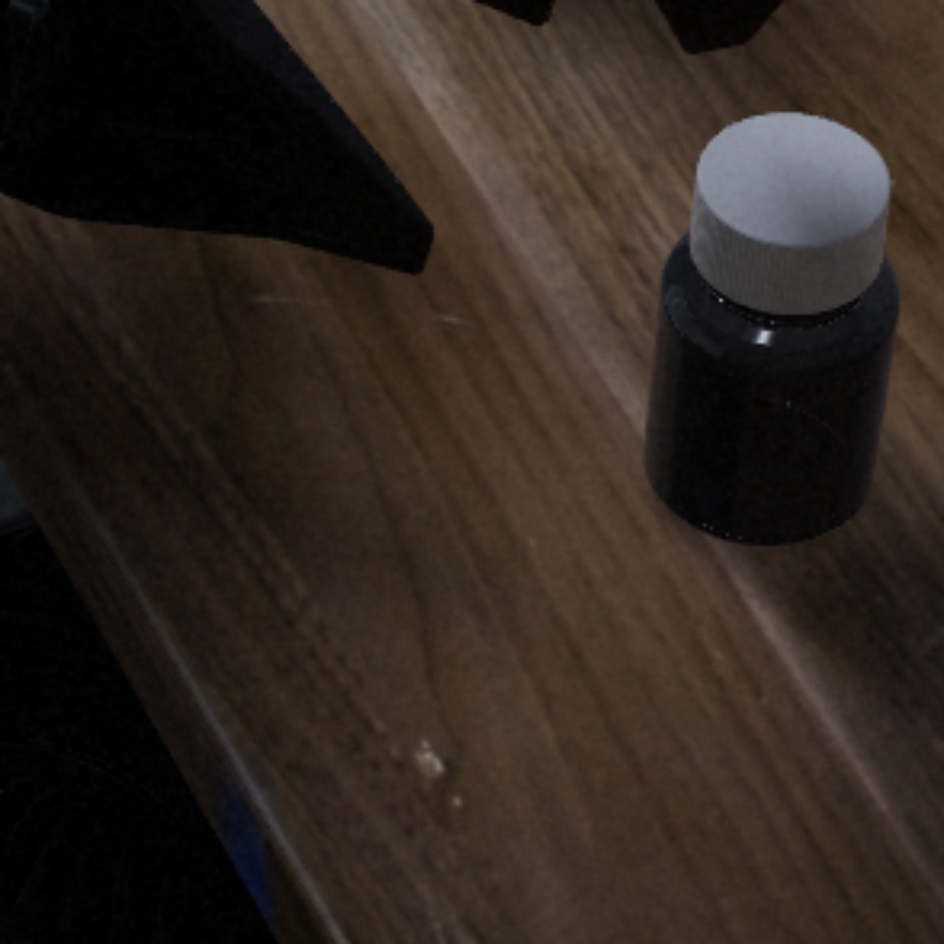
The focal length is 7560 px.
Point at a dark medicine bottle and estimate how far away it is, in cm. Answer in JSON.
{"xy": [740, 473], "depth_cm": 146.1}
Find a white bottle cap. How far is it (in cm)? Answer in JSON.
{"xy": [762, 236], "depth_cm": 142.6}
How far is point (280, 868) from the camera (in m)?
1.41
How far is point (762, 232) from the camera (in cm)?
142.7
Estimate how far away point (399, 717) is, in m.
1.44
